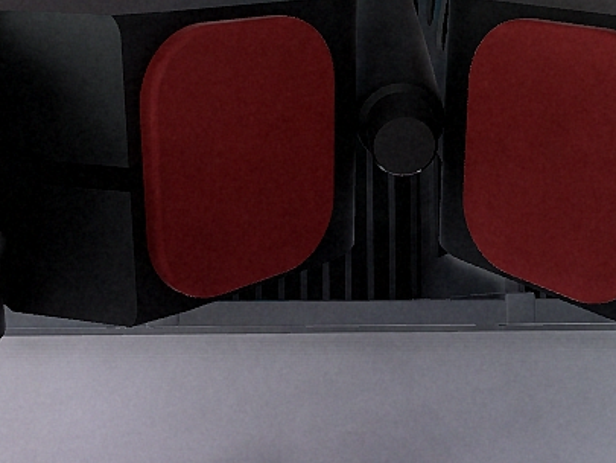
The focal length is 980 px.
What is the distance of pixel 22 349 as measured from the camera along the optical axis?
30.2cm

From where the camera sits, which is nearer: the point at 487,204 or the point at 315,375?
the point at 487,204

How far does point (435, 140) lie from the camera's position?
13.8 centimetres

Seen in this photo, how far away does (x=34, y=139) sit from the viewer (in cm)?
11.7

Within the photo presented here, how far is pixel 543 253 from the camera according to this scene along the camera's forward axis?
12.6 cm

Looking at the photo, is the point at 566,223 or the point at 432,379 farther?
the point at 432,379

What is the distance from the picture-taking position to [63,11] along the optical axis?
0.112 meters

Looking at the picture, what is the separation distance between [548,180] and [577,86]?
13 millimetres

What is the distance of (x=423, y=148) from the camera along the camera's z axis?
5.43 inches

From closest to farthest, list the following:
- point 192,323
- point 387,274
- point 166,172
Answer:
point 166,172, point 192,323, point 387,274

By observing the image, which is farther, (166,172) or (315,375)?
(315,375)

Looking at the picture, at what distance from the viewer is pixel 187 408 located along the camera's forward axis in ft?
0.999

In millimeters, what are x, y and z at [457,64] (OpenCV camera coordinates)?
(21, -23, 136)

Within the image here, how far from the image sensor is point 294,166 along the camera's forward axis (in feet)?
0.424

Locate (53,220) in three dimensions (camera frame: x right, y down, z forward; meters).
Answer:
(-0.031, -0.001, 0.120)

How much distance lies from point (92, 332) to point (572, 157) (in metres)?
0.208

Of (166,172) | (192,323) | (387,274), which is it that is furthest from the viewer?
(387,274)

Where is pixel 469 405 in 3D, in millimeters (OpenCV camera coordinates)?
(52, 56, 312)

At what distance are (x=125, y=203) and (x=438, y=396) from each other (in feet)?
0.699

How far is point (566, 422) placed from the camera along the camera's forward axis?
0.314 meters

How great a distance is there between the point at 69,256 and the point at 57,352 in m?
0.191

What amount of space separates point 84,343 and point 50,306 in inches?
7.28

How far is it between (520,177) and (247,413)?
19.6cm
